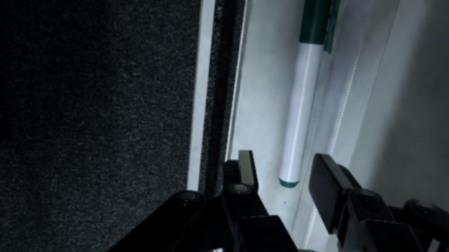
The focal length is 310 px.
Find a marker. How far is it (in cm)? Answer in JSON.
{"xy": [308, 67], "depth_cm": 21.3}
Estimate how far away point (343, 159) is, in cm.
24.5
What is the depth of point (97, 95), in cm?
80.0
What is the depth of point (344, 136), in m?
0.235
